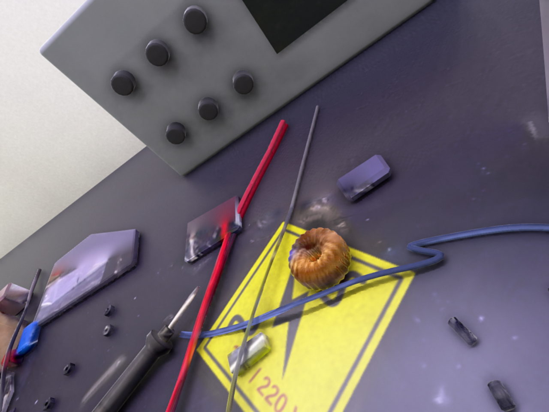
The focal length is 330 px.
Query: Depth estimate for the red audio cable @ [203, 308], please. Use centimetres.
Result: Depth: 20.4 cm.
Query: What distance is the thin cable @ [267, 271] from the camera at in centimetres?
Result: I'd say 18.9 cm.
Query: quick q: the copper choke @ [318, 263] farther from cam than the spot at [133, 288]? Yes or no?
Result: No.
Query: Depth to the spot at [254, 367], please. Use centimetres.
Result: That's 16.7 cm.
